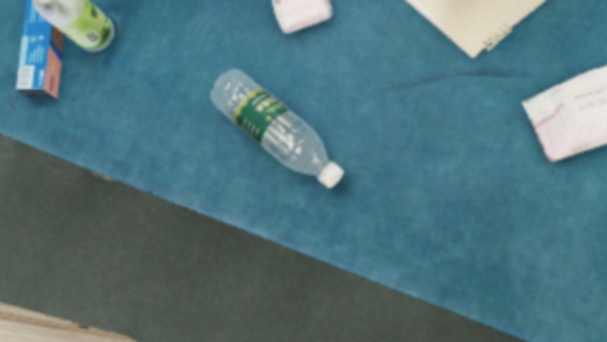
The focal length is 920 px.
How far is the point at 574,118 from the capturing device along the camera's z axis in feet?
3.95

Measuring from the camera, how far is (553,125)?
1216 mm

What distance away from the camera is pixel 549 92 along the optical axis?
1.23 metres

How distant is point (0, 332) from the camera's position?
1325 mm

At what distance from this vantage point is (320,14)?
4.324 feet

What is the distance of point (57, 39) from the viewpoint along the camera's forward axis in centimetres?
139.9

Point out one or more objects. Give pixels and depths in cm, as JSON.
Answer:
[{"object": "clear water bottle", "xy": [283, 137], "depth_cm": 124.1}]

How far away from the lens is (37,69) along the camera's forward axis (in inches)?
53.83
